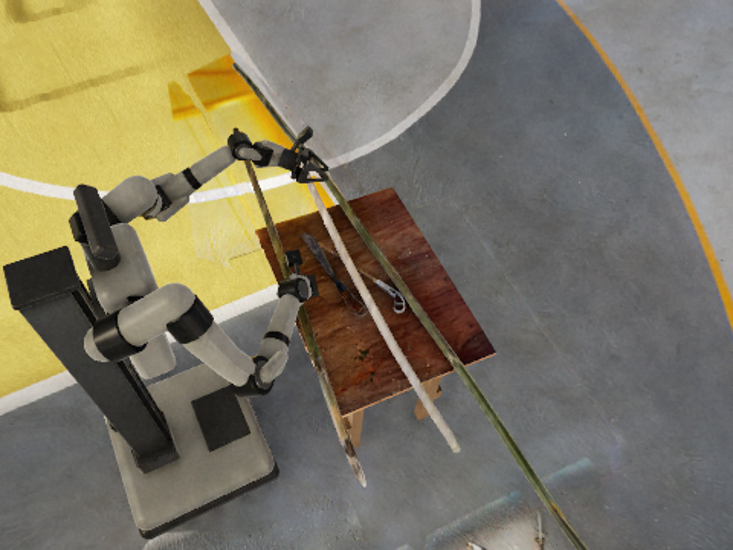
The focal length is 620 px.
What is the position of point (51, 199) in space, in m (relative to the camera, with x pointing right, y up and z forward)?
(-1.484, 0.356, 2.899)

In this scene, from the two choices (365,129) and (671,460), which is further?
(365,129)

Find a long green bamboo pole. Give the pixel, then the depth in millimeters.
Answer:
(364,234), 1970 millimeters

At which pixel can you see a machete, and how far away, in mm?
(358,310), 1810 mm

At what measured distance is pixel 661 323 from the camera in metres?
2.686

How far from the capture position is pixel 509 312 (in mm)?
2677

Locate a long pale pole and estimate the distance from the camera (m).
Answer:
(445, 428), 1.634 m

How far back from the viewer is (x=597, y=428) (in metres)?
2.400

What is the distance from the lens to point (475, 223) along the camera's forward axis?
116.01 inches

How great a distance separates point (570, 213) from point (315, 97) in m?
1.498

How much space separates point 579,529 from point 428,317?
1.036 metres

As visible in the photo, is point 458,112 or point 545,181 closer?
point 545,181

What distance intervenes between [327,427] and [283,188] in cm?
122.7

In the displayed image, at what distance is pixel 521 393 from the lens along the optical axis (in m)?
2.467

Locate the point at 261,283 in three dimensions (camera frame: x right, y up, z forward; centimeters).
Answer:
(-45.8, -3.6, 269.6)

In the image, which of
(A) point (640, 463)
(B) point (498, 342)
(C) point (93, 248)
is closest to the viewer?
(C) point (93, 248)

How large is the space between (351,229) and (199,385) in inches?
31.47

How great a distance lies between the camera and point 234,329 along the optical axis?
8.409 ft

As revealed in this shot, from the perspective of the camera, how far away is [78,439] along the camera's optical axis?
227.4cm

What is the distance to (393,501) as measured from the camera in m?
2.206
